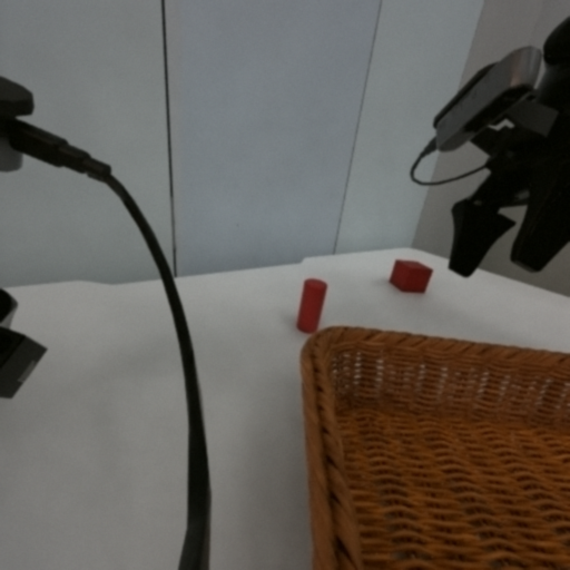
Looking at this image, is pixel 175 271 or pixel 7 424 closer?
pixel 7 424

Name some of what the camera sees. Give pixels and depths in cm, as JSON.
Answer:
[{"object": "red cylinder", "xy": [314, 305], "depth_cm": 28.6}, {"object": "brown wicker basket", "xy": [323, 403], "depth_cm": 12.8}, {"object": "red cube", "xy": [415, 275], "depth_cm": 45.6}]

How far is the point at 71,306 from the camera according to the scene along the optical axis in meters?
0.286

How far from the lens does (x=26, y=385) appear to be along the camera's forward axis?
0.619ft

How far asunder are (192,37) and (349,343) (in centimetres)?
41.7

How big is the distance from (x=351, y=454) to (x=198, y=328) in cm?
18.9

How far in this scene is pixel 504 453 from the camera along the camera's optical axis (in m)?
0.186

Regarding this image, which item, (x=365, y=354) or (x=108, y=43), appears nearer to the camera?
(x=365, y=354)

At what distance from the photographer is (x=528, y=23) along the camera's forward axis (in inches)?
31.90

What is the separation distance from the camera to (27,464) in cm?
14.4

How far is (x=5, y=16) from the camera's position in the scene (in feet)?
0.788

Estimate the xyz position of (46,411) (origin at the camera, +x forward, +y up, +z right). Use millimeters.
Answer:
(173, -85, -160)

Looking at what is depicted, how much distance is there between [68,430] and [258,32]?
50.9cm

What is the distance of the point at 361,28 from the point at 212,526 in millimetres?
697

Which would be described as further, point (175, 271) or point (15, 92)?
point (175, 271)

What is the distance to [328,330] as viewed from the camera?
193 millimetres

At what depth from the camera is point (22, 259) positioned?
307 mm

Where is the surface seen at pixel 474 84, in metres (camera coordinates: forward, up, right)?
(0.199, 0.155, 0.147)
